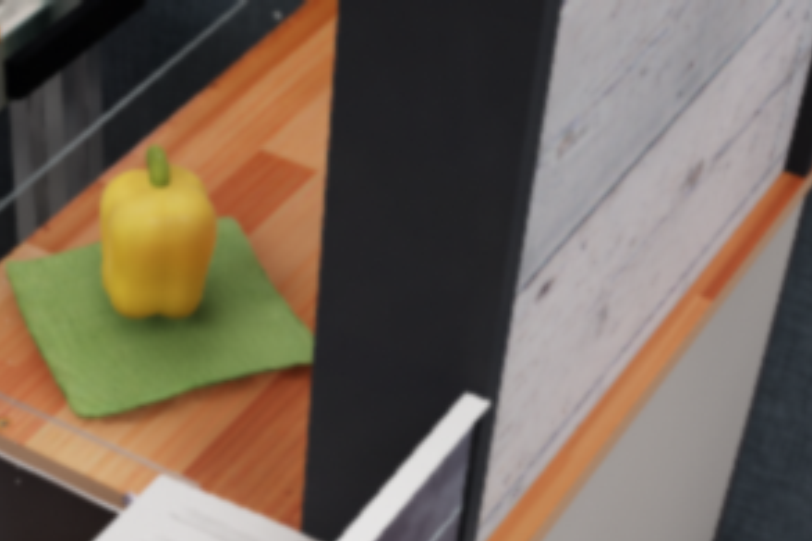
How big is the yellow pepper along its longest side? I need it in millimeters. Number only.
68
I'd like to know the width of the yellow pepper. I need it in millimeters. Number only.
48
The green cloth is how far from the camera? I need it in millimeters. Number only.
814
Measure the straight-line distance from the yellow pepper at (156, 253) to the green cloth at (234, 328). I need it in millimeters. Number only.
51
